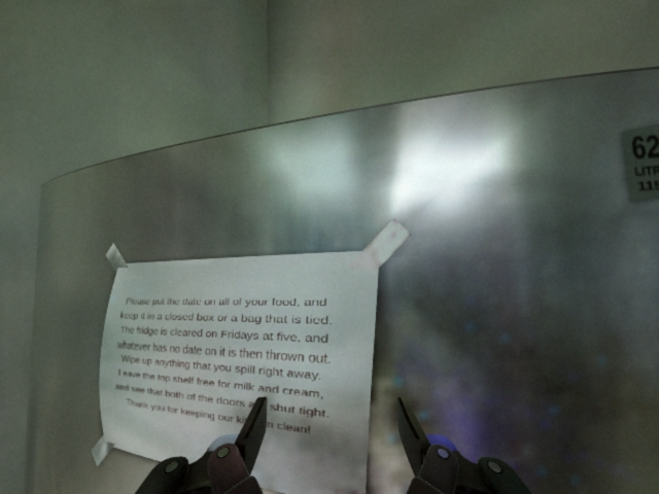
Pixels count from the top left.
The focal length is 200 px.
Prompt: distance from camera to the spot at pixel (470, 198)?
Options: 58.6 cm | 29.5 cm | 14.9 cm
Response: 14.9 cm

Prompt: Camera distance of the spot at pixel (624, 152)?
Options: 2.9 cm | 13.6 cm | 1.4 cm | 6.3 cm
Response: 13.6 cm

Prompt: Work out whether the spot at pixel (426, 48) or the spot at pixel (402, 371) is the more distant one.
Options: the spot at pixel (402, 371) | the spot at pixel (426, 48)
Response: the spot at pixel (426, 48)

Prompt: Need depth of the spot at pixel (508, 378) from the camera.
Options: 13.9 cm | 24.4 cm
Response: 13.9 cm

Prompt: Could you estimate how far the spot at pixel (495, 165) is from the camera?
Options: 26.4 cm | 47.4 cm | 14.7 cm
Response: 14.7 cm

Prompt: camera to the spot at pixel (589, 166) distance pls
Options: 20.8 cm | 13.8 cm
Response: 13.8 cm

Prompt: What distance is there between the spot at pixel (426, 48) and the spot at pixel (495, 165)?
Options: 253.4 cm | 61.6 cm | 30.3 cm | 124.9 cm
Response: 124.9 cm

